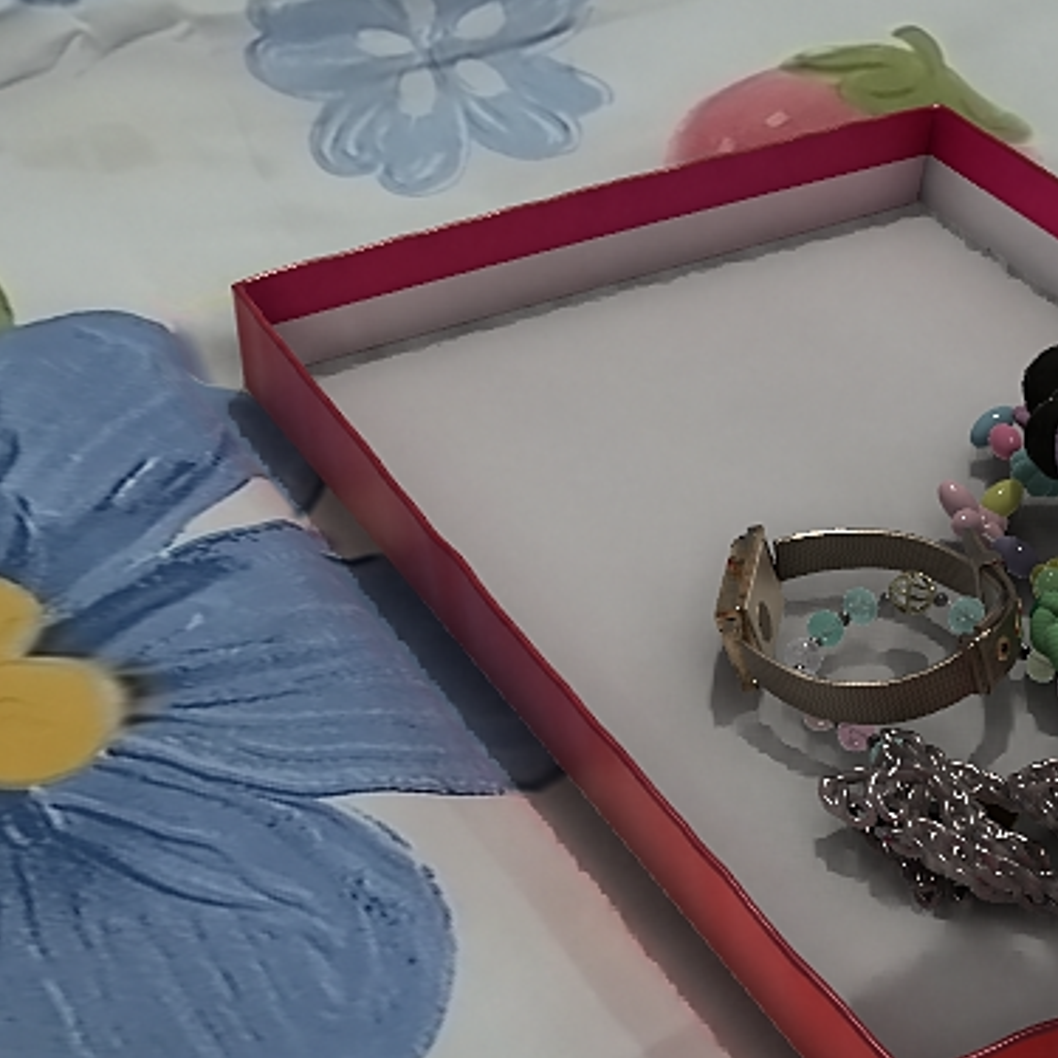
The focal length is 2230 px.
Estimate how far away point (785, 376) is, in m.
0.566
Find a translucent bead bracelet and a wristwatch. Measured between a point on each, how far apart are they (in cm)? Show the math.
Translucent bead bracelet: at (960, 619), depth ~ 46.6 cm
Wristwatch: at (757, 585), depth ~ 46.9 cm
Offset across the image ~ 4.3 cm
Depth offset = 46.9 - 46.6 = 0.3 cm
Total distance = sqrt(offset across the image**2 + depth offset**2) = sqrt(4.3**2 + 0.3**2) = 4.3 cm
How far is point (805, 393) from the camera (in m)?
0.560
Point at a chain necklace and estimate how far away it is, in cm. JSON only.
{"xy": [960, 859], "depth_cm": 41.6}
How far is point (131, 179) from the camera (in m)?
0.621
